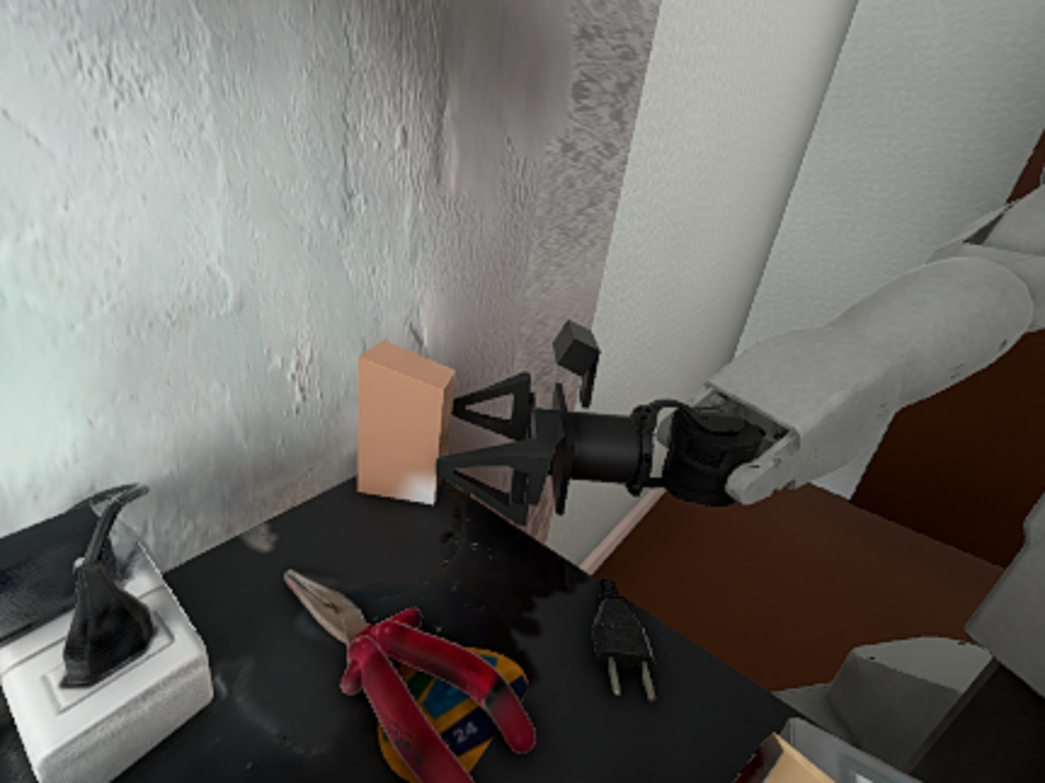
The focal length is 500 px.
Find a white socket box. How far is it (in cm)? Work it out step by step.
Pixel: (100, 631)
Opposite edges: (43, 519), (139, 758)
Apparent size = √((139 - 43)² + (758 - 519)²) = 258 px
Physical size ≈ 12.2 cm
Distance = focal length · physical size / apparent size = 500 · 12.2 / 258 = 23.6 cm
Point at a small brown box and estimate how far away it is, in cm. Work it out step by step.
Pixel: (410, 447)
Opposite edges: (395, 497), (409, 351)
Apparent size = √((409 - 395)² + (497 - 351)²) = 147 px
Physical size ≈ 12.2 cm
Distance = focal length · physical size / apparent size = 500 · 12.2 / 147 = 41.5 cm
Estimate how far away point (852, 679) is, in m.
0.762
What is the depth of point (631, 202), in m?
0.779
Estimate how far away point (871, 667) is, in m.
0.740
